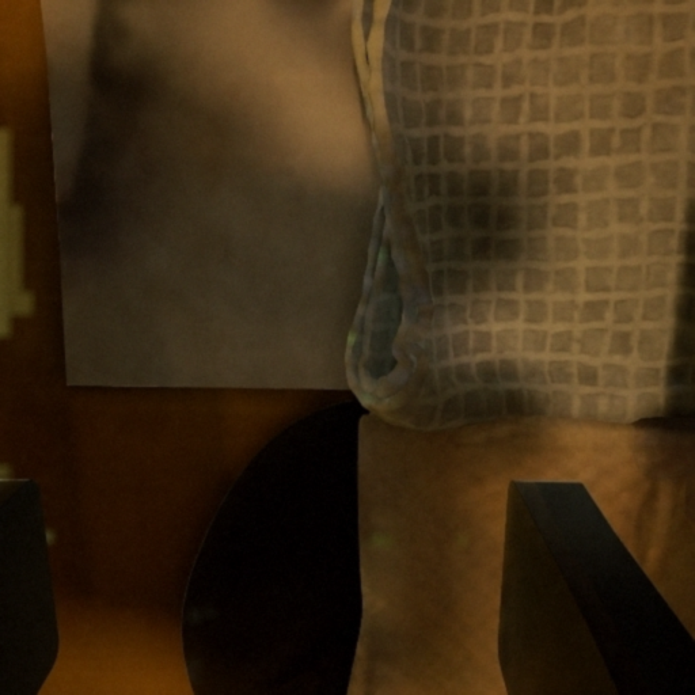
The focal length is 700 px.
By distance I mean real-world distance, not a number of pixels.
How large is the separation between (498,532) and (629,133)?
6.46 inches

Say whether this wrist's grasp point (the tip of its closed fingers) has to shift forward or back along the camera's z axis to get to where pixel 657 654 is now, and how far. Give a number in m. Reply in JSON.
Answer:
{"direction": "back", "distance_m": 0.031}

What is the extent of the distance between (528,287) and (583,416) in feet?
0.188

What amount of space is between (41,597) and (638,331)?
256 mm

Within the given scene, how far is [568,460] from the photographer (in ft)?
0.927

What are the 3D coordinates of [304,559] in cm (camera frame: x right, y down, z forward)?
(-1.9, 9.5, 31.5)

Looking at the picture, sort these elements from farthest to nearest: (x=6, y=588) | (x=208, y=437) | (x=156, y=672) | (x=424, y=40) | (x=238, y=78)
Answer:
(x=156, y=672) > (x=208, y=437) > (x=238, y=78) > (x=424, y=40) > (x=6, y=588)

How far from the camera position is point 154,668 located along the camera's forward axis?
1.145ft

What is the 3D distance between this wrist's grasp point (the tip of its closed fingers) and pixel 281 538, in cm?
24.5

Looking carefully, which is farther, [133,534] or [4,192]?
[133,534]

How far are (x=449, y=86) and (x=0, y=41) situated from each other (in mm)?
169

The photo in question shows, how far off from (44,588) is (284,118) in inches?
8.83

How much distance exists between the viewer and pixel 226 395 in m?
0.311

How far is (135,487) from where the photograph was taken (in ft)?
1.052

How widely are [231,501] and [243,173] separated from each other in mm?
141

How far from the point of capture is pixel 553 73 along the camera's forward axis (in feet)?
0.828

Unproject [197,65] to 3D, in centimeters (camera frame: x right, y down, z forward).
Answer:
(-5.5, -10.2, 25.6)

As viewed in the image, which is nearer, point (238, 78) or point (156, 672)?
point (238, 78)

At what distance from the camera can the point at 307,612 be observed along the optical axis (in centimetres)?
32.1

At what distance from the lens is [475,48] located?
24.4cm

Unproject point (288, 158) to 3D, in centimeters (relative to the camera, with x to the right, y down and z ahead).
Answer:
(-2.3, -7.3, 27.0)

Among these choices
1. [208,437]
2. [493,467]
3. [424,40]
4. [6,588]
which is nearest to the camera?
[6,588]

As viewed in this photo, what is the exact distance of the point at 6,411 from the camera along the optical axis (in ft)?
1.004

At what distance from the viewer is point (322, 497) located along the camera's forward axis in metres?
0.307

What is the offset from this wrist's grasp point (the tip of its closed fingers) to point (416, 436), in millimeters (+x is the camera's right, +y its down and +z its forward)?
(34, 13, 199)

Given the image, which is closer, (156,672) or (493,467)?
(493,467)

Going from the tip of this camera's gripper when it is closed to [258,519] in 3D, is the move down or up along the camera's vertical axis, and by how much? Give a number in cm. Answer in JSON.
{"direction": "down", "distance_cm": 5.3}
